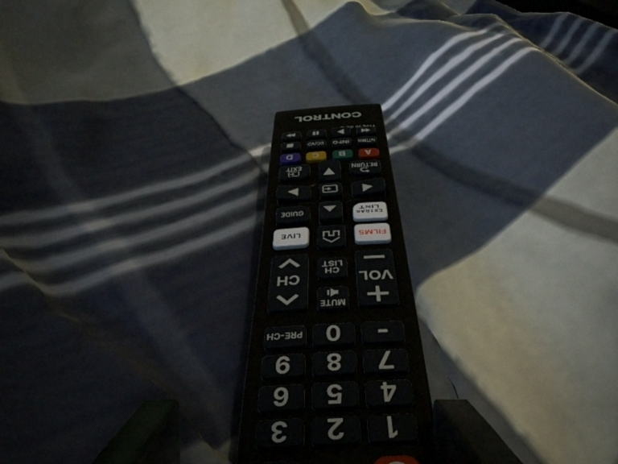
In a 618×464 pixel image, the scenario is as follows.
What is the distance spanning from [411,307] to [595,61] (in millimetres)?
256

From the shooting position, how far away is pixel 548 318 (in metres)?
0.186

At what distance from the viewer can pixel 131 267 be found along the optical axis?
0.572 ft

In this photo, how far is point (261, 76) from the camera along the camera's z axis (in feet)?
0.958

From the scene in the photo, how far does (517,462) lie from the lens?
0.093m

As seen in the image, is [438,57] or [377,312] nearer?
[377,312]

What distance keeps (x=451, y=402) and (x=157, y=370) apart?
0.073 metres

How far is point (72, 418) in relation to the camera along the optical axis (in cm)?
13.3

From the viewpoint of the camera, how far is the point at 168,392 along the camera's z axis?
5.62 inches

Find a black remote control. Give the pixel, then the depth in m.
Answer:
[359, 299], 0.153 m

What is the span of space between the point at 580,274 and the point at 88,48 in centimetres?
21.9

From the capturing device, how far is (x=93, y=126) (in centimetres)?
23.0

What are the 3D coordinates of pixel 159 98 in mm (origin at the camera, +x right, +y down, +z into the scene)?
(-65, -58, 260)

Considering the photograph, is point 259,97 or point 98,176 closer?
point 98,176

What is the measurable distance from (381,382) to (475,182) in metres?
0.130

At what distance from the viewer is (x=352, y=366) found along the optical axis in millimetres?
137

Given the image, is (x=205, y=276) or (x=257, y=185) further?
(x=257, y=185)

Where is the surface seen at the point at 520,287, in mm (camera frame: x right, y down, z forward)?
(70, 18, 197)
